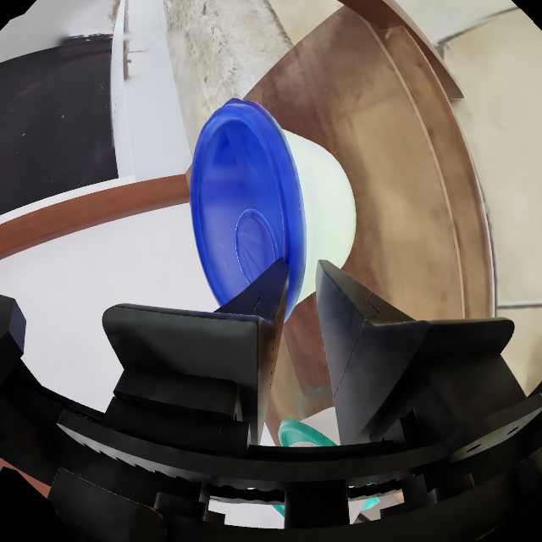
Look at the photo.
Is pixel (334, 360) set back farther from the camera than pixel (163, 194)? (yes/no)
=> no
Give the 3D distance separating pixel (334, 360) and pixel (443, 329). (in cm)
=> 5 centimeters
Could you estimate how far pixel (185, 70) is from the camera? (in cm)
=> 37 centimeters
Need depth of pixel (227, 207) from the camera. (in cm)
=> 15 centimeters
